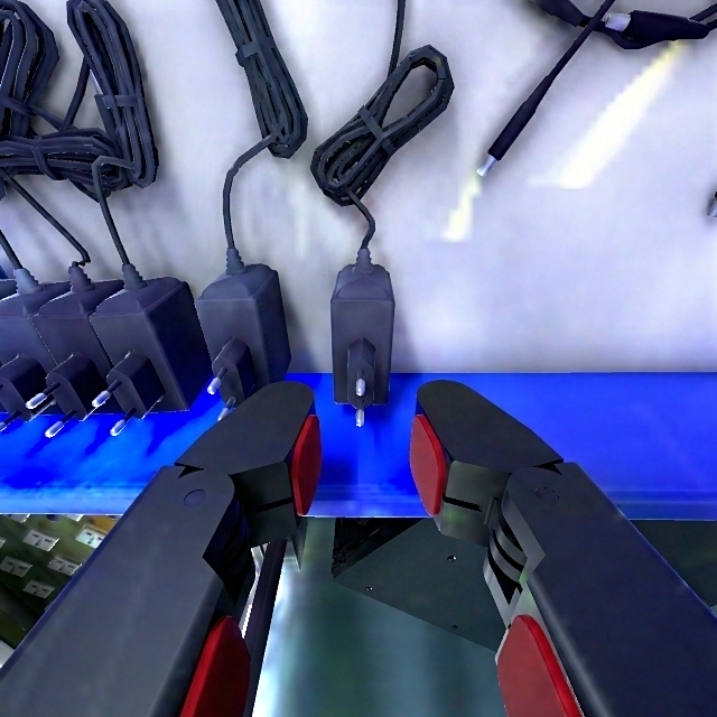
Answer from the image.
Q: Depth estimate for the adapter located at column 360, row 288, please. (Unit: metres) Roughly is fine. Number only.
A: 0.18
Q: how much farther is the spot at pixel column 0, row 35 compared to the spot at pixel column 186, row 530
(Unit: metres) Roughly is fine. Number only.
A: 0.07
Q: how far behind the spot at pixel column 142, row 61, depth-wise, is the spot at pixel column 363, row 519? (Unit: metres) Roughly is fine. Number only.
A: 0.45
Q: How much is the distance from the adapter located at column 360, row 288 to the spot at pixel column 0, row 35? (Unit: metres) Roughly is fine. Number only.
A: 0.20
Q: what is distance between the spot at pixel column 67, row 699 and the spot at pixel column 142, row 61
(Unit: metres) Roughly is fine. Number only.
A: 0.24
